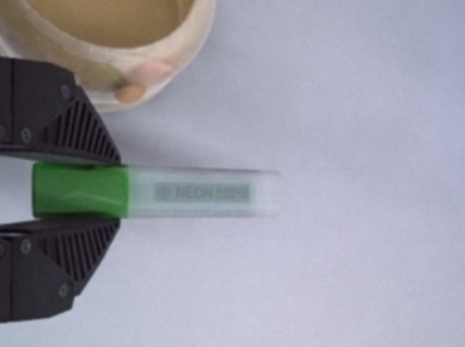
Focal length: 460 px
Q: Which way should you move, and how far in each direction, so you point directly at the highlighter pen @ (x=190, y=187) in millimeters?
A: right: 42; up: 1
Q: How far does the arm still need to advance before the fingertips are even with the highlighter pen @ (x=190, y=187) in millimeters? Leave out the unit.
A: 13
